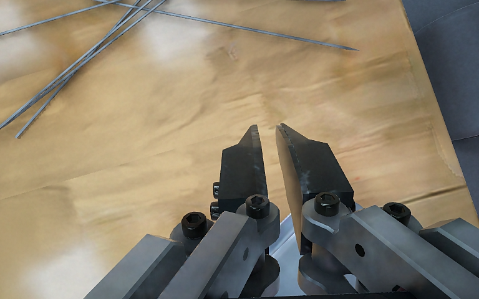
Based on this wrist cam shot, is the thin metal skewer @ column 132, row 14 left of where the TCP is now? yep
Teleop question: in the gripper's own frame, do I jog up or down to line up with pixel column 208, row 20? Shift up.
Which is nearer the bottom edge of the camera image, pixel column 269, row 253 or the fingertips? Pixel column 269, row 253 is closer to the bottom edge than the fingertips.
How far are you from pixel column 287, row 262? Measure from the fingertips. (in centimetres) The fingertips are 17.7cm from pixel column 287, row 262.
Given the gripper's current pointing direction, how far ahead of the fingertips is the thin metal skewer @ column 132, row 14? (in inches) Approximately 7.4in.
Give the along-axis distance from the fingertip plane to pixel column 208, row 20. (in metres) Something like 0.186m.
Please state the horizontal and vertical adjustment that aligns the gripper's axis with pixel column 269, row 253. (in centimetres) Go 1.1cm right and 12.2cm down.
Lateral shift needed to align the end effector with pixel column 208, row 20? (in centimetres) It comes to 3.9cm left.
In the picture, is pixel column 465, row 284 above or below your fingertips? In the picture, pixel column 465, row 284 is below the fingertips.
